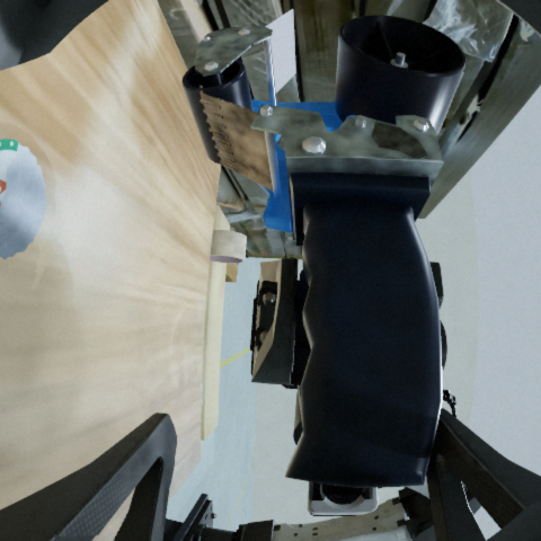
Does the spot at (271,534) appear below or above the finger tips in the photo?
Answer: Below.
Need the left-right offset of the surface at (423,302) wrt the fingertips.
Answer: 38 mm right.
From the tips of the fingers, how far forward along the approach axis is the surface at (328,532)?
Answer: 97 mm.
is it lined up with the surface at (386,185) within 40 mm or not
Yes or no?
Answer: No.
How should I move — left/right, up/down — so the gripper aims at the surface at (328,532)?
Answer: 47 mm right, 385 mm down.
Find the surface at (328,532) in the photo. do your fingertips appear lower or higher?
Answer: Higher.
